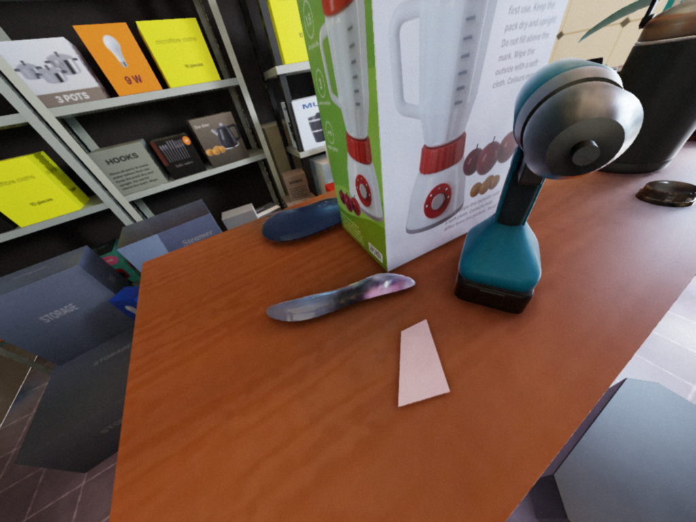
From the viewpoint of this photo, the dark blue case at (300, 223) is 0.437 m away.
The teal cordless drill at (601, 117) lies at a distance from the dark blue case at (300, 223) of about 0.402 m.
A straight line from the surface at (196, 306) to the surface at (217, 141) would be 1.465 m long.
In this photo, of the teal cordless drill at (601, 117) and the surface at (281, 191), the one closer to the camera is the teal cordless drill at (601, 117).
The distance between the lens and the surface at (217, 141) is 1.378 m.
